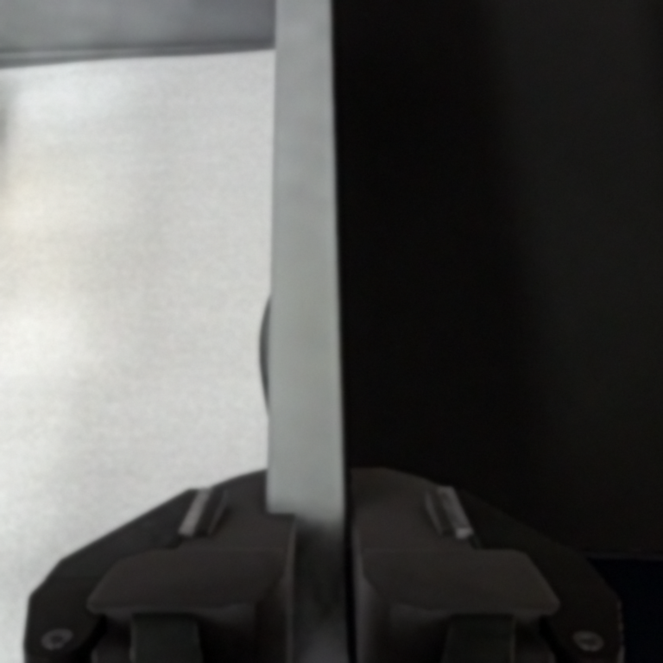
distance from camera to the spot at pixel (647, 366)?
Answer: 27.6 cm.
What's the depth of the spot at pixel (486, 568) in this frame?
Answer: 10.6 cm.
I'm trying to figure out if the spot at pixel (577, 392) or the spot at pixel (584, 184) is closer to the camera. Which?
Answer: The spot at pixel (577, 392).
